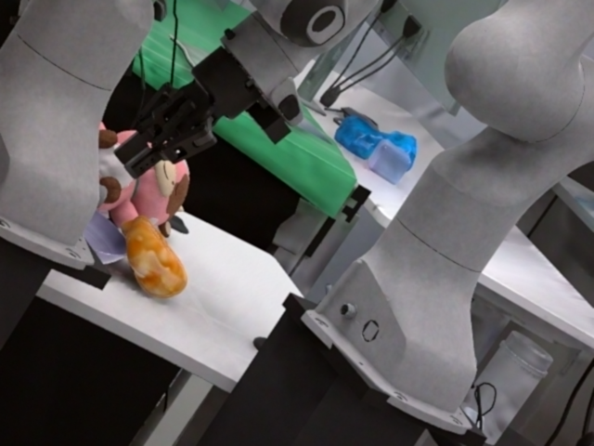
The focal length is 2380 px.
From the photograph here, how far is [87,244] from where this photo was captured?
2252mm

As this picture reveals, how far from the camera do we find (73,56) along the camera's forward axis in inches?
86.23

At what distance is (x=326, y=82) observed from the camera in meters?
4.53

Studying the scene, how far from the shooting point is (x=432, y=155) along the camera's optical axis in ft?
14.65

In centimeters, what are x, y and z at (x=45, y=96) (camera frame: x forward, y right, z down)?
(219.1, -23.2, -11.7)

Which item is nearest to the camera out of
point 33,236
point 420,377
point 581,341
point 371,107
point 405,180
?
point 33,236

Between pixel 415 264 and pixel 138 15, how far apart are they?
452 mm

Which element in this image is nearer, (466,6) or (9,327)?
(9,327)

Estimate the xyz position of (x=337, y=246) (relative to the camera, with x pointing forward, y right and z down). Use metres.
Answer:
(3.605, 0.061, 0.036)

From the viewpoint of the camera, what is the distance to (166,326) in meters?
2.62

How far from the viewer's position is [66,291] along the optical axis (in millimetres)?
2523

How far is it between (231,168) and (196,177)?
54 millimetres

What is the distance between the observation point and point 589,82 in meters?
2.46

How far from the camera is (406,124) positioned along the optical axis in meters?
4.62

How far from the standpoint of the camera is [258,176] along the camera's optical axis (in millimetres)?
3520

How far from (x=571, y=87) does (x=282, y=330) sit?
41.2 centimetres

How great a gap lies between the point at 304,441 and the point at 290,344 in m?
0.12

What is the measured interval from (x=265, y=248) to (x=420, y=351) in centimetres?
115.2

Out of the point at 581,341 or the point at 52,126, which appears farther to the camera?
the point at 581,341

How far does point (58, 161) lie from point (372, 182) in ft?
5.39

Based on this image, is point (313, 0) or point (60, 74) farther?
point (313, 0)

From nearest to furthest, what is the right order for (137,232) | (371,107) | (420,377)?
1. (420,377)
2. (137,232)
3. (371,107)

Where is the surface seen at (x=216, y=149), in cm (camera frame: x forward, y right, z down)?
(348.4, -11.8, -10.8)
